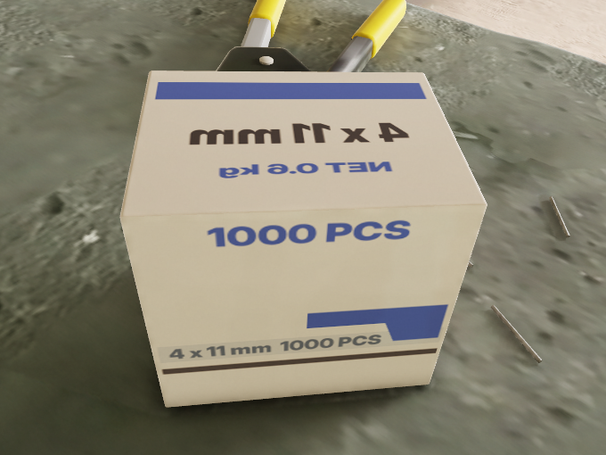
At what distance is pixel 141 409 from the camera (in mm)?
251

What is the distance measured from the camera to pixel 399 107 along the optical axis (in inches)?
8.98

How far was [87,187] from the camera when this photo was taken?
1.160 feet

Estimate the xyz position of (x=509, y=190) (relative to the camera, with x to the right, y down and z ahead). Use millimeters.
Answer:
(132, -24, 366)

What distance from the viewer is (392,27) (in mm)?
508

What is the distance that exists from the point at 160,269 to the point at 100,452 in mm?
92

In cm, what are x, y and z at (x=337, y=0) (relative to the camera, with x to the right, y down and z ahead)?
(3.4, -22.3, 57.3)

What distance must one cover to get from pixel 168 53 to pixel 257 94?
0.904ft

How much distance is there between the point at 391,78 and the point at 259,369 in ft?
0.433

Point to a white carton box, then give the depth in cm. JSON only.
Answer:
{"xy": [351, 199], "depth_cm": 18.6}

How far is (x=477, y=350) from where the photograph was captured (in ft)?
0.905

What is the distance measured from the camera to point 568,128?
0.422 meters

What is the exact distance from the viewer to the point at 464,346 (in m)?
0.277

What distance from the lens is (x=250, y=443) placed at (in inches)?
9.48

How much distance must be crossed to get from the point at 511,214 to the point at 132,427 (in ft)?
0.784

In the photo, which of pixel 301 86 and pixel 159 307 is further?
pixel 301 86

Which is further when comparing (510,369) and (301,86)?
(510,369)

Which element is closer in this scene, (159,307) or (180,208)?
(180,208)
